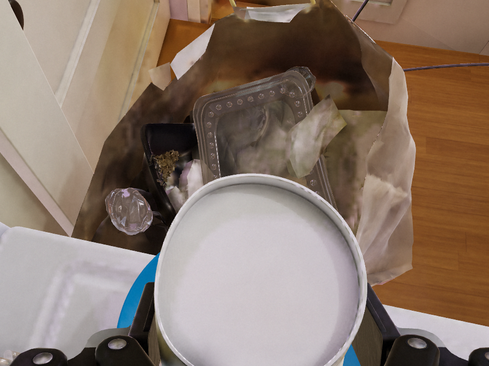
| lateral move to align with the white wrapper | 86 millimeters right |
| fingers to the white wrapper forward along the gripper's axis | 350 millimeters |
